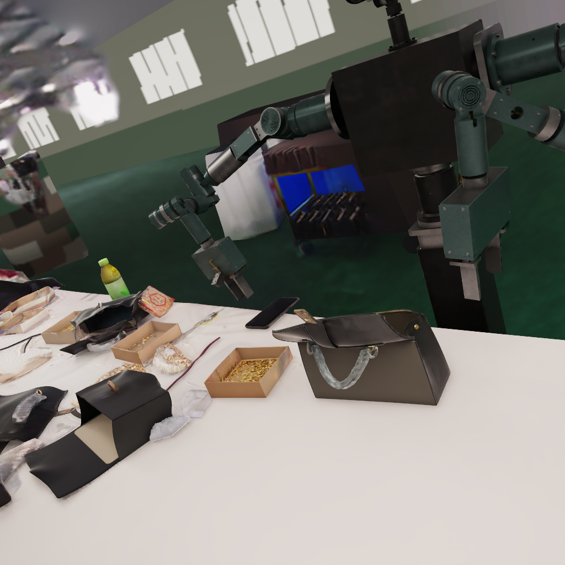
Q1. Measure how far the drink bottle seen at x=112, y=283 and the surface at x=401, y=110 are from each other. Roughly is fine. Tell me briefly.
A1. Around 1.1 m, point to point.

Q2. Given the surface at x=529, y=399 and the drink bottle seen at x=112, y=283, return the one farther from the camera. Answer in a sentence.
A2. I'd go with the drink bottle seen at x=112, y=283.

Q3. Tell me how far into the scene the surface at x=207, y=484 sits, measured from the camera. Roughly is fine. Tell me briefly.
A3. Roughly 1.0 m.

